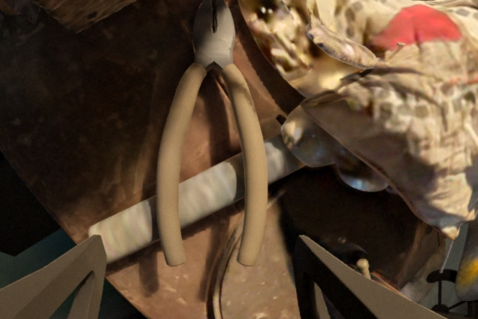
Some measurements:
[INFO] TCP correction for the beige handled pliers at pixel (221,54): Right by 1cm, up by 6cm
[INFO] gripper lateral delta to the spot at pixel (445,98): Right by 11cm
[INFO] forward reach from fingertips to the beige handled pliers: 10cm
